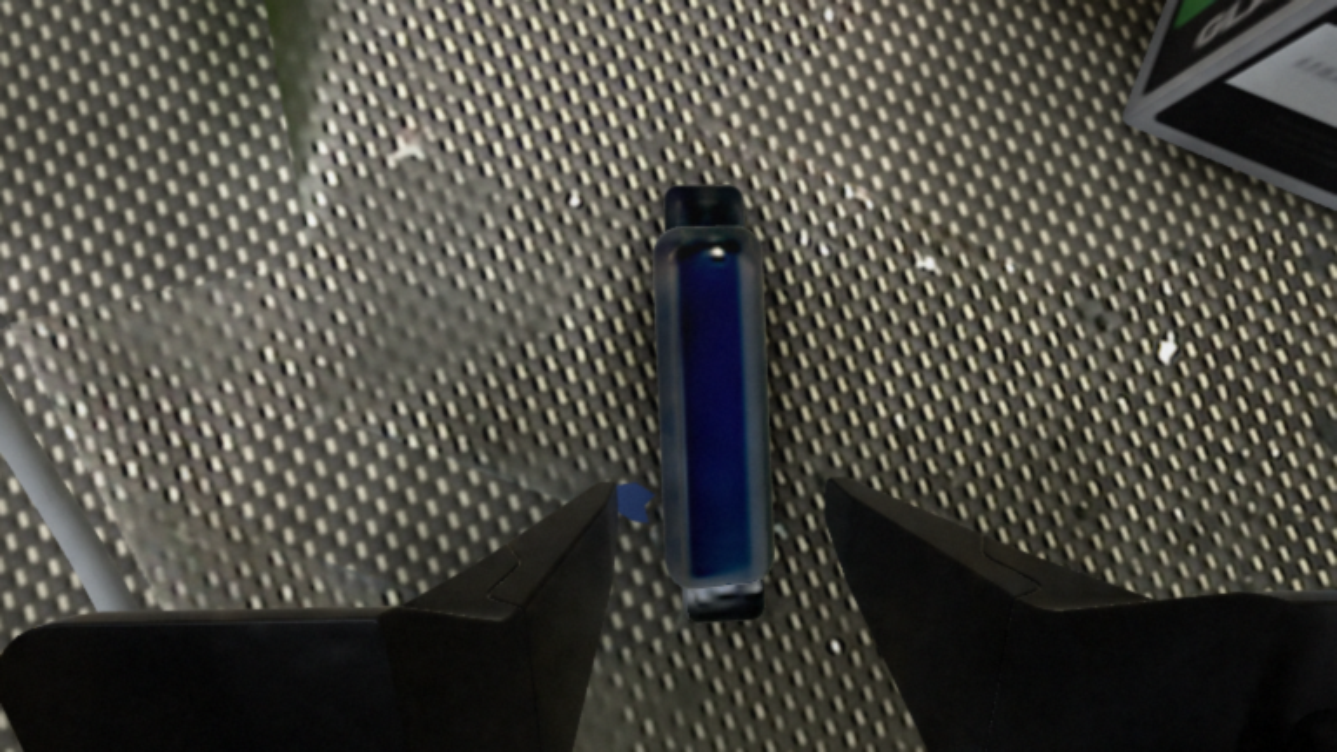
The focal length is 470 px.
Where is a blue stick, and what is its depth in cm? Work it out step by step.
Location: (718, 530)
Endpoints: (704, 184), (722, 621)
Apparent span = sqrt((722 - 704)^2 + (621 - 184)^2) = 437 px
Actual span ≈ 11.1 cm
Distance from the camera = focal length * actual span / apparent span = 470 * 11.1 / 437 = 11.9 cm
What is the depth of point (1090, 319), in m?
0.138
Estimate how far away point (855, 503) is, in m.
0.089
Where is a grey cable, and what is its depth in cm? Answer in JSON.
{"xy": [58, 503], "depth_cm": 9.9}
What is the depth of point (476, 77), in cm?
13.7
